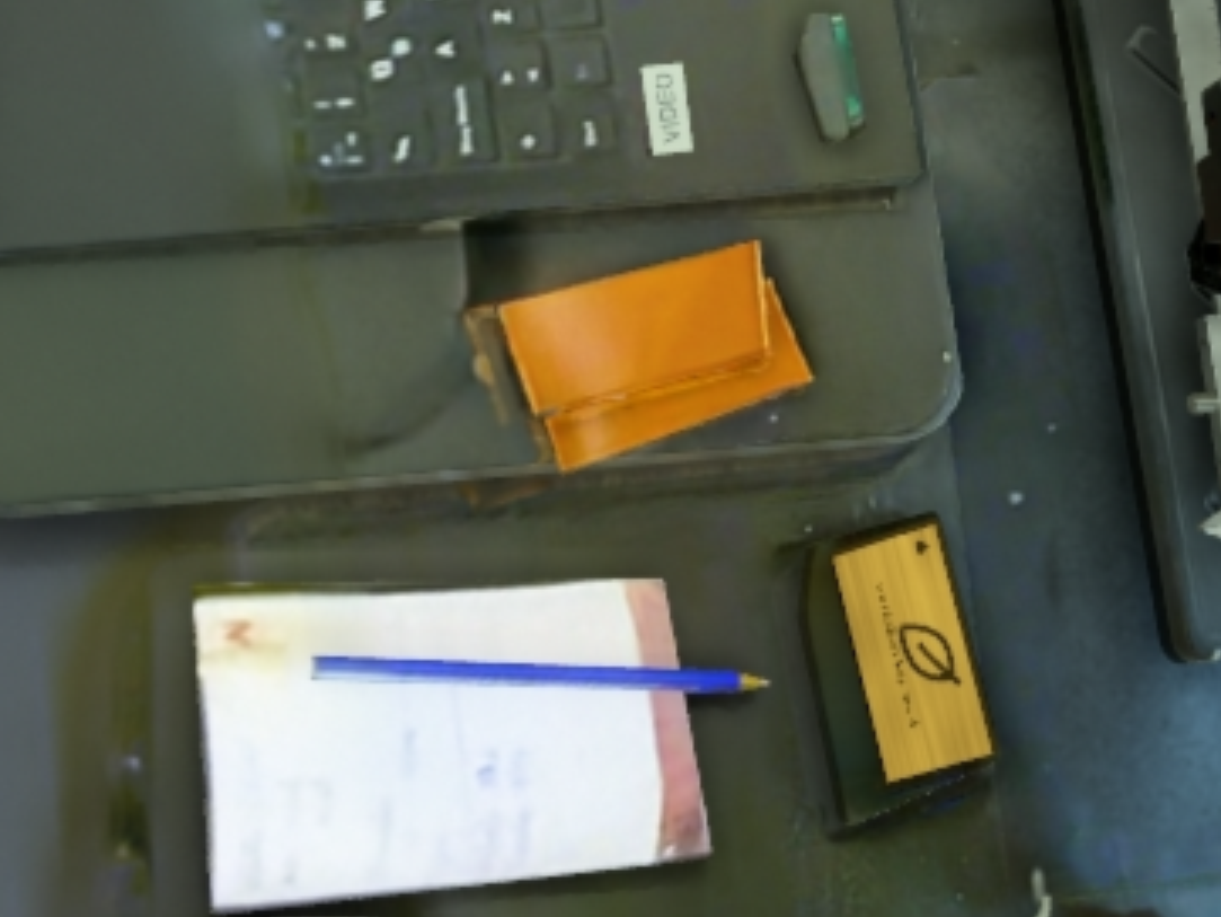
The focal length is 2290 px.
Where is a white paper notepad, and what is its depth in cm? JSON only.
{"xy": [559, 763], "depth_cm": 67.9}
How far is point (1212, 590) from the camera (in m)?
0.729
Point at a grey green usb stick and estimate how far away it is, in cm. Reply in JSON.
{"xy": [830, 32], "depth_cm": 70.6}
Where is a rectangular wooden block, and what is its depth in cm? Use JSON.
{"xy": [881, 600], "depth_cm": 70.9}
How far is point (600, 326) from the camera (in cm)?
68.0
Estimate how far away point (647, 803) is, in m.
0.682
